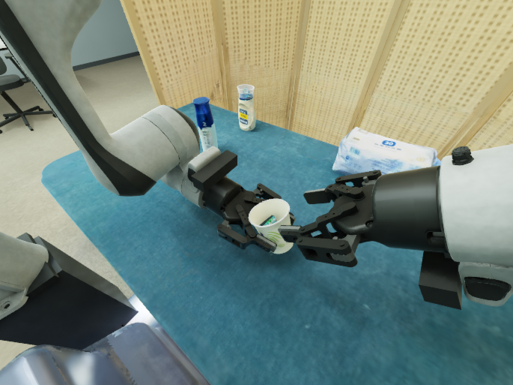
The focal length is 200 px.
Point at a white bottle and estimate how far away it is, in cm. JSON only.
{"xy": [246, 108], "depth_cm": 70.3}
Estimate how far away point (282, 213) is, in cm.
37.0
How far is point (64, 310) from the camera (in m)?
0.446
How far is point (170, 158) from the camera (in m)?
0.333
